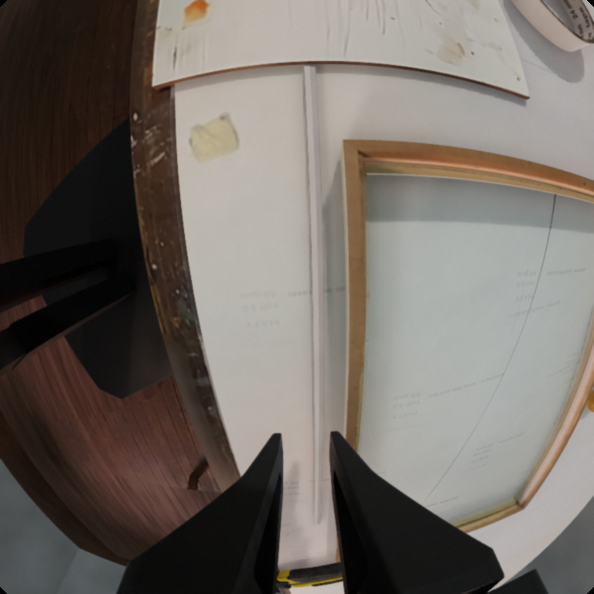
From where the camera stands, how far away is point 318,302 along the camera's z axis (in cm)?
12.8

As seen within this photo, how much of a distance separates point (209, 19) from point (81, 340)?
2.765 ft

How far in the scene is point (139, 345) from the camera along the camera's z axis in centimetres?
64.8

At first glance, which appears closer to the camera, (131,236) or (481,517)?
(481,517)

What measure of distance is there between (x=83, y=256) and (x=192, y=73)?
535 millimetres

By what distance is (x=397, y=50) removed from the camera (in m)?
0.093

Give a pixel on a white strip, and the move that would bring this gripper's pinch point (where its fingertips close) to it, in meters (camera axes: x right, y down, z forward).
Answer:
(318, 476), offset (0.010, 0.061, 0.061)

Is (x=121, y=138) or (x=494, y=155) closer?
(x=494, y=155)

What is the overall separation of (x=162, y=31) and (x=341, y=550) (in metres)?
0.233

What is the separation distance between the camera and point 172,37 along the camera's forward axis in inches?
3.54

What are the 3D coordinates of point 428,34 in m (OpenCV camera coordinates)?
(0.066, -0.132, 0.089)

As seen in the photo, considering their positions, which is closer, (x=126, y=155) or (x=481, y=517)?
(x=481, y=517)

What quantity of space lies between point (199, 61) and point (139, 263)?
0.589m

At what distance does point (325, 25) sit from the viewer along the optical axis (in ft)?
0.296

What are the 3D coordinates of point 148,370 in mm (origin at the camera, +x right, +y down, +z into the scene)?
(-393, 193, 668)

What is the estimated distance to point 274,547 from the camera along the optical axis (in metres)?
0.065

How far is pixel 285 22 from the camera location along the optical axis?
0.090 meters

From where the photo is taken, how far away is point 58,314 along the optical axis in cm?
35.7
